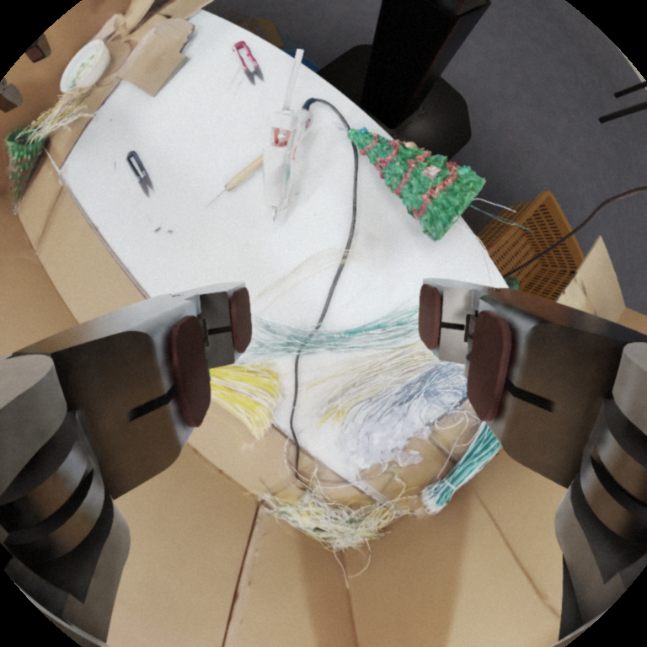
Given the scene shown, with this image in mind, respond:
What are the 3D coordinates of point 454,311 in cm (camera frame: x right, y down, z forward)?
(5.6, -0.5, 10.9)

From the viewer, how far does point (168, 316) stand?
0.063 meters

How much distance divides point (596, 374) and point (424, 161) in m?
0.293

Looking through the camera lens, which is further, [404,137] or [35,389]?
[404,137]

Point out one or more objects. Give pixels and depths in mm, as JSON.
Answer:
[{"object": "white hot glue gun", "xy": [276, 149], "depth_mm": 240}, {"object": "green tree figurine", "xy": [403, 169], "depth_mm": 268}, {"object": "awl", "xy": [248, 173], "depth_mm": 319}, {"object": "brown cardboard sheet", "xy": [155, 71], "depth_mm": 266}]

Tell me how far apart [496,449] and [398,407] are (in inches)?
8.07

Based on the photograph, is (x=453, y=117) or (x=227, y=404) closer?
(x=227, y=404)

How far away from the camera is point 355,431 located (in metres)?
0.423

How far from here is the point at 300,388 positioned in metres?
0.404

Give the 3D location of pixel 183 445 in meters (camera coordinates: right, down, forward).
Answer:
(-0.036, 0.031, 0.061)

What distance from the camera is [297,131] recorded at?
256mm

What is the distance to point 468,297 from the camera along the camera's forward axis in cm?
10.4

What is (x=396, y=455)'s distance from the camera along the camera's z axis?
42.2 cm

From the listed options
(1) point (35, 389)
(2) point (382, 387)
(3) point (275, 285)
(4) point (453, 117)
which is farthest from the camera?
(4) point (453, 117)

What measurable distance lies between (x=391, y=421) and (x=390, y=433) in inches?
0.98

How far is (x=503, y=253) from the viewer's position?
1.035m

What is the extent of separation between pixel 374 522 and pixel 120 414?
0.602 meters

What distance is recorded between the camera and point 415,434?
413 mm
